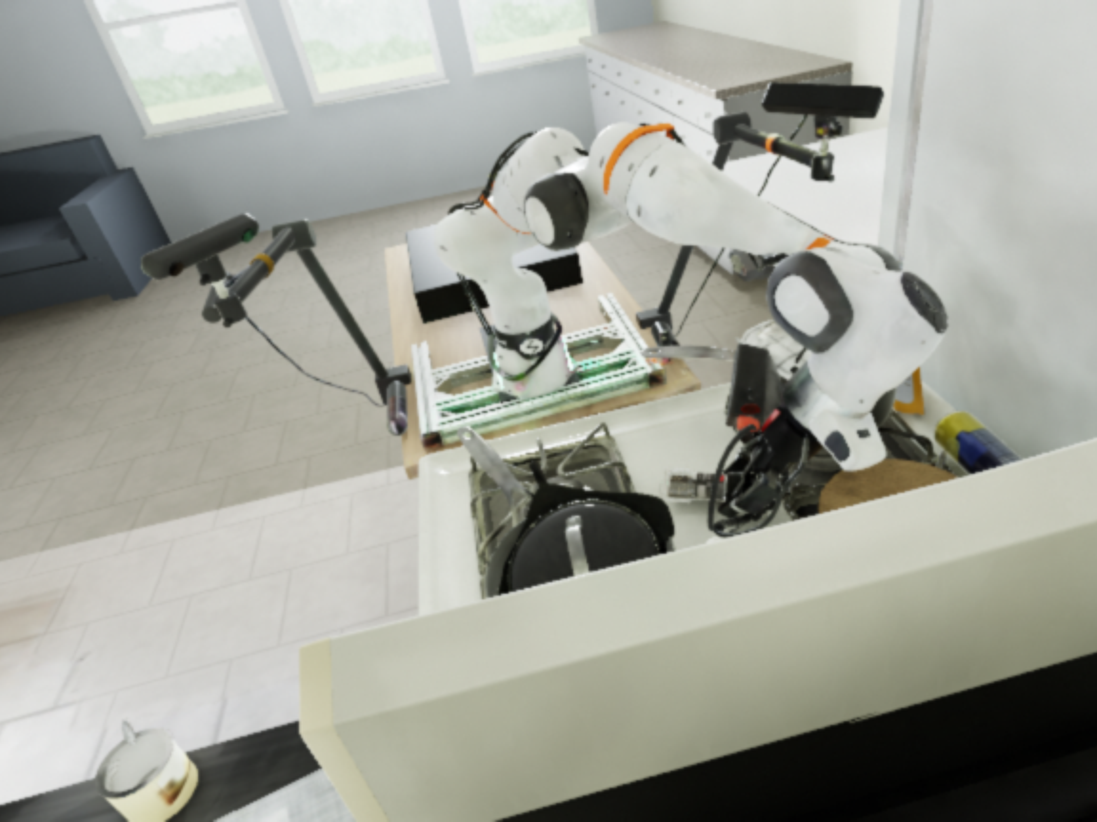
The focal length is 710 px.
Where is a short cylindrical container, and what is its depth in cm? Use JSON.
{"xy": [155, 763], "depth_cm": 90.0}
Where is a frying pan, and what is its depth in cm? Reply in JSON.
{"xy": [503, 550], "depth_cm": 79.8}
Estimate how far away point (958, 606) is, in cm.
50.3
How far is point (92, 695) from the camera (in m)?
1.947
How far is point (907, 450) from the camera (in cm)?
96.5
